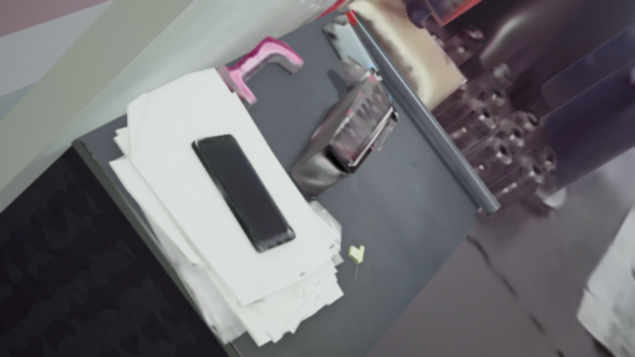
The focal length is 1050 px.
Query: Farther one, the black phone at (225, 168) or the long grey bar at (474, 182)?
Result: The long grey bar.
Query: Guess how far pixel (212, 243) is from the lens. [metres]
Result: 1.32m.
Query: What is the distance between the camera and pixel (131, 260)? [metres]
Result: 1.33m.
Query: In the actual world, the black phone at (225, 168) is how far from the long grey bar at (474, 182)? [metres]
Result: 0.61m.
Query: Is pixel (186, 347) nearer than 2m to the camera or not? True or false?
Result: True.
Query: Which sits closer to the camera, pixel (136, 88) or pixel (255, 124), in this frame?
Result: Pixel (136, 88).
